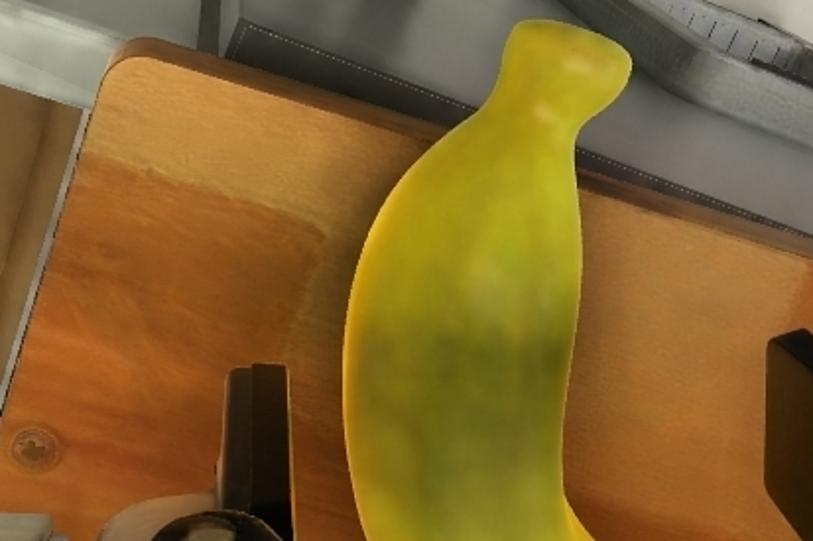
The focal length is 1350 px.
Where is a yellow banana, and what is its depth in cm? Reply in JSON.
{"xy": [455, 233], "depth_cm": 16.3}
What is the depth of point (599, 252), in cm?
19.3
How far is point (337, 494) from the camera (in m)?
0.203
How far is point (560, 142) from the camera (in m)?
0.169
